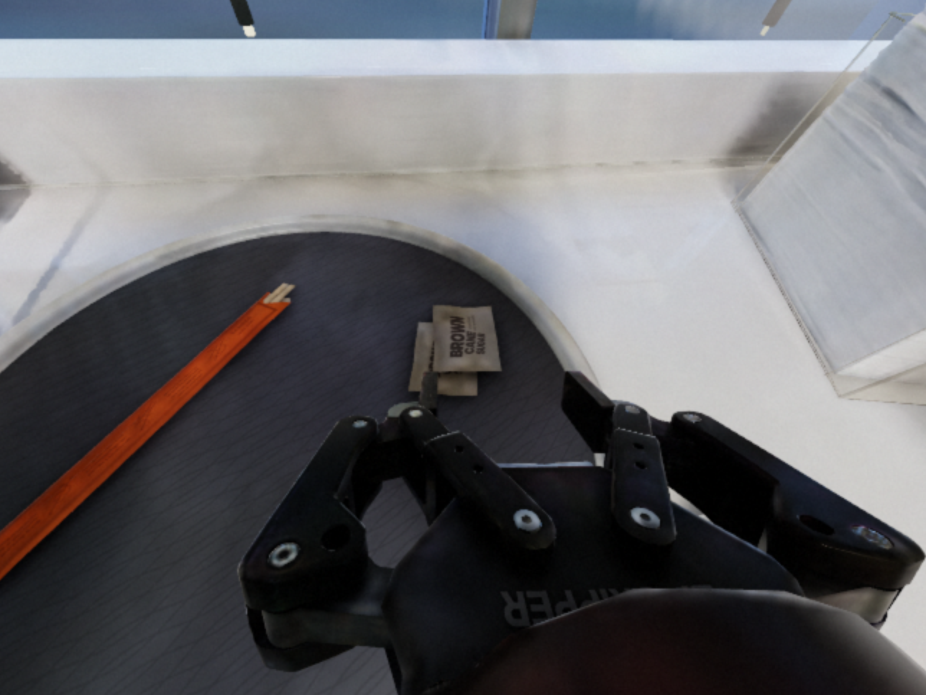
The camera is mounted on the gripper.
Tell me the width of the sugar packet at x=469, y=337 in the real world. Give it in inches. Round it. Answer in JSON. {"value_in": 2}
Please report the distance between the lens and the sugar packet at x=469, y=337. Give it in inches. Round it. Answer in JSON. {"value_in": 10}
